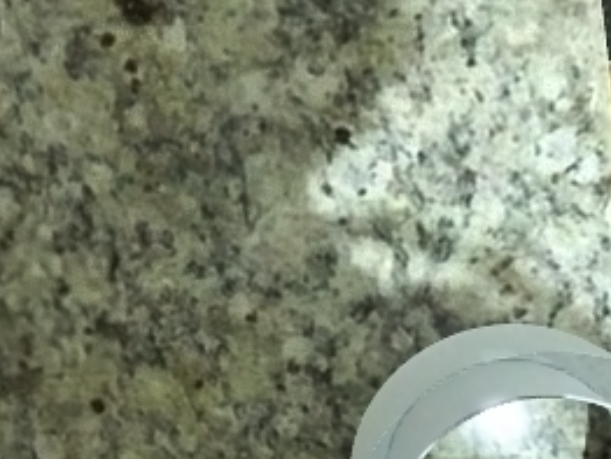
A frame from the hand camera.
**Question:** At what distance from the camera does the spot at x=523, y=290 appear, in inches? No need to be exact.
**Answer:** about 5 in

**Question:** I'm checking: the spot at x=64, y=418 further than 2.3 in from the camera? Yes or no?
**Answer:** yes

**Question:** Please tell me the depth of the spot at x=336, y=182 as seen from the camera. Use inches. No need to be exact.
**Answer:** about 5 in

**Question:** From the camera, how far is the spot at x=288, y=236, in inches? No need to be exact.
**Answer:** about 5 in

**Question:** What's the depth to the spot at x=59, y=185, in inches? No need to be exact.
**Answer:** about 6 in

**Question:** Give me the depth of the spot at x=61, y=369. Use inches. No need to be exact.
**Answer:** about 6 in

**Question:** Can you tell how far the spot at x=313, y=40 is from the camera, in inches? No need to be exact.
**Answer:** about 5 in

